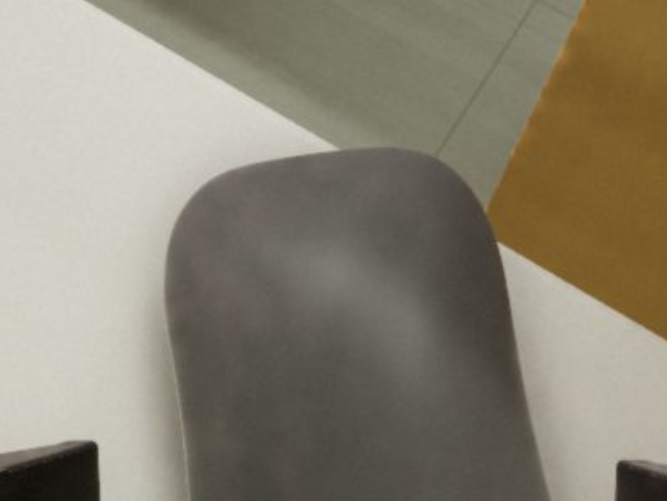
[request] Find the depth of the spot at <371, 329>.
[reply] 151 mm
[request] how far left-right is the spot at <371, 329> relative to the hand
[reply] 4 mm to the right
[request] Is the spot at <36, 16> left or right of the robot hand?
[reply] Left
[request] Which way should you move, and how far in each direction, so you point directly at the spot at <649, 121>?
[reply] 90 mm to the right, 21 mm up
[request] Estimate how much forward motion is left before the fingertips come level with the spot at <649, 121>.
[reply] 171 mm
